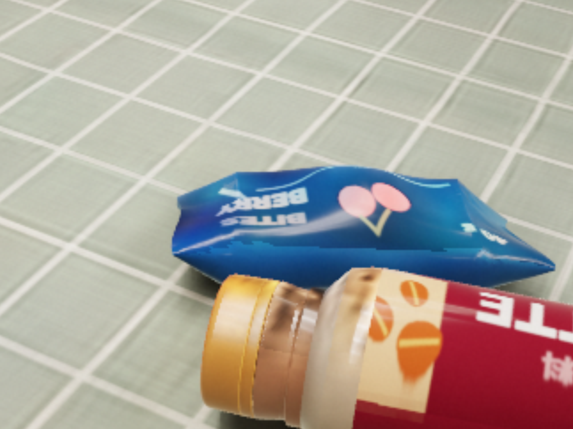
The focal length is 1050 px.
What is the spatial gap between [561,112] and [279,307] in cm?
22.6

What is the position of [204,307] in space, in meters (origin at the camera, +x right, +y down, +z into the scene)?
(-0.027, 0.030, 0.342)

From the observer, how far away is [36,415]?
0.301 m

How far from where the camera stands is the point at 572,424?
251 millimetres

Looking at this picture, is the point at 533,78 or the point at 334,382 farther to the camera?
the point at 533,78

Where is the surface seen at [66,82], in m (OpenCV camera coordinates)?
(-0.095, -0.057, 0.450)

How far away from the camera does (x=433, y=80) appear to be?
468mm

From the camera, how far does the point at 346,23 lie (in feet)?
1.666

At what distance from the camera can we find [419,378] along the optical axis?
0.256 m

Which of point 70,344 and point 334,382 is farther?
point 70,344

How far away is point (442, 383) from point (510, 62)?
10.44 inches

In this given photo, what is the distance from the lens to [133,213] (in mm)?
379

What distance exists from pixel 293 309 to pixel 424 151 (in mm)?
165

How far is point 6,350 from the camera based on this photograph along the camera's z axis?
32.1 centimetres

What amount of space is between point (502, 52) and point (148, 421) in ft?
0.905

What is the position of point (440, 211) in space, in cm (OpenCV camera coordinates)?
(5.1, -0.1, 34.8)

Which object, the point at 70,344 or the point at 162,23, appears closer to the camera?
the point at 70,344

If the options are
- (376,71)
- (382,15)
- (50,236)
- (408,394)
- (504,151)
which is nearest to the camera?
(408,394)

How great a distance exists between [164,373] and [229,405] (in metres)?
0.045

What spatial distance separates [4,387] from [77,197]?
9.5 cm

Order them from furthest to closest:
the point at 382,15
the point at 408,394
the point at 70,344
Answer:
the point at 382,15
the point at 70,344
the point at 408,394

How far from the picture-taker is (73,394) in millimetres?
308

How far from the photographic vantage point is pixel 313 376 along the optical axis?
0.870 feet
